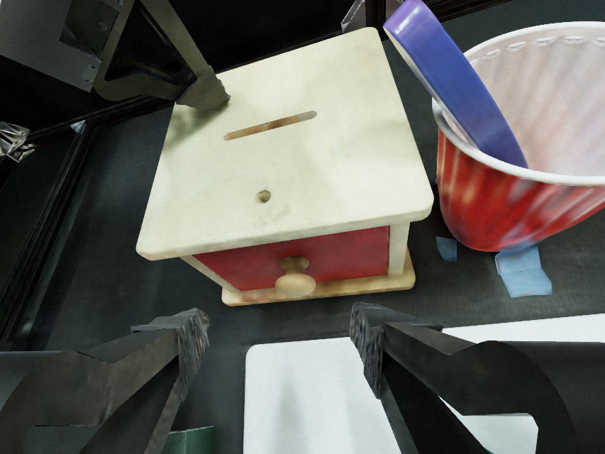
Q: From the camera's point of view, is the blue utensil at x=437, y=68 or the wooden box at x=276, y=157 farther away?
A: It would be the wooden box.
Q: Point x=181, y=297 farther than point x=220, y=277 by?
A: Depth difference is 4.9cm.
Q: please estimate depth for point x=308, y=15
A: It's about 35.8cm away.
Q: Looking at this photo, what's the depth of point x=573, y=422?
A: Roughly 3.8cm from the viewpoint.
